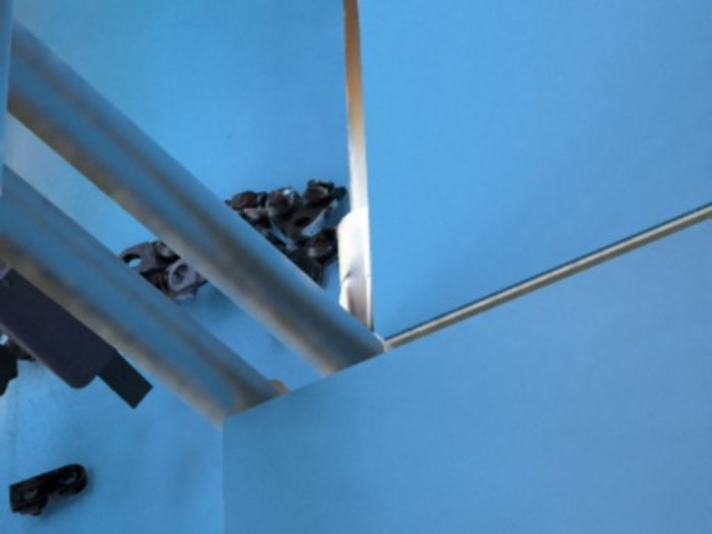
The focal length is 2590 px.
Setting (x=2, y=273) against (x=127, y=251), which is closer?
(x=2, y=273)

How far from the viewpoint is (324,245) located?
1381mm

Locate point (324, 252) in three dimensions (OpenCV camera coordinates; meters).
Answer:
(-0.017, -0.008, 1.381)

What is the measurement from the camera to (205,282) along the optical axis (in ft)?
4.612

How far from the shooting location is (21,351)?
4.820 ft

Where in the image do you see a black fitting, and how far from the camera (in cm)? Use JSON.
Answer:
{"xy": [24, 495], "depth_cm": 141.5}

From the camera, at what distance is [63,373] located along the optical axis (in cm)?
124.8

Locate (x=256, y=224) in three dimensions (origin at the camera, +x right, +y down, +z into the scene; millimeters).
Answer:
(-54, -23, 1418)

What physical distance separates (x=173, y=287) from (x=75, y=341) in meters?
0.179

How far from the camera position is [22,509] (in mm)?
1402

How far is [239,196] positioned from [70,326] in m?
0.221

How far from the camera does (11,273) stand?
3.951 feet

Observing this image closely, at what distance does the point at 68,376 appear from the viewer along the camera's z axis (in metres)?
1.250

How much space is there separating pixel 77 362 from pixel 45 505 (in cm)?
18.5

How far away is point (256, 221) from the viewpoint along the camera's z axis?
4.650 ft

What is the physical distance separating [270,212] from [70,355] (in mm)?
211

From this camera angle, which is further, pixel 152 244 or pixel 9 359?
pixel 152 244
